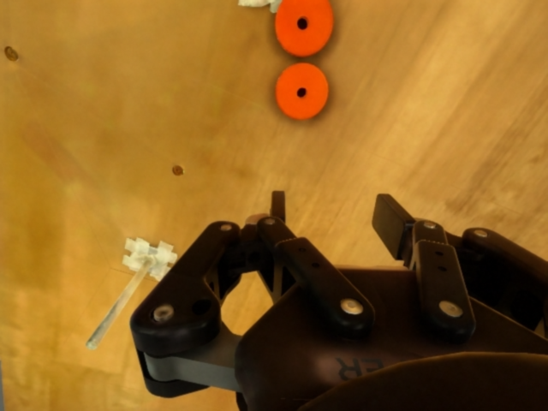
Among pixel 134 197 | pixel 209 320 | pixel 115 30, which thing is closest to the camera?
pixel 209 320

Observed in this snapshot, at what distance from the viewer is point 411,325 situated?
0.245 feet

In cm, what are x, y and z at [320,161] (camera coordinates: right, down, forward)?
(3.8, -3.6, 22.9)

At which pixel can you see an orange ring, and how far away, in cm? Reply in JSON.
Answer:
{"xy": [285, 100], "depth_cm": 19.8}

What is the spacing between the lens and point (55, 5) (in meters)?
0.183

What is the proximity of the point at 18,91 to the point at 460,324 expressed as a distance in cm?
29.6

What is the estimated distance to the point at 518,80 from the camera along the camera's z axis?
7.83 inches

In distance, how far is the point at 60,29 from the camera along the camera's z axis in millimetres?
190

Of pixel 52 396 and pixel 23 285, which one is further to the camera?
pixel 52 396

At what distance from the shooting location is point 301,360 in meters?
0.065

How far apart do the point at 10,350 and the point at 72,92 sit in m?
0.343

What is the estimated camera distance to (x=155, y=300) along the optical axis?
0.077 meters

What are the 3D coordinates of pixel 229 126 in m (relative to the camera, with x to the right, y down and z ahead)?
(-0.034, -0.061, 0.217)

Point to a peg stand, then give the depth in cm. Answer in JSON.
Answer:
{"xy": [154, 259], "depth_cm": 27.2}

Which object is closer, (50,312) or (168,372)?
(168,372)

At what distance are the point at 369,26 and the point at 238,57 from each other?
0.295 feet

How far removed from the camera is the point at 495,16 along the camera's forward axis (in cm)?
18.2

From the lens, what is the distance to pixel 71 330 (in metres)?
0.326

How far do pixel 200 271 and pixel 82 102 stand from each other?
19.7 cm
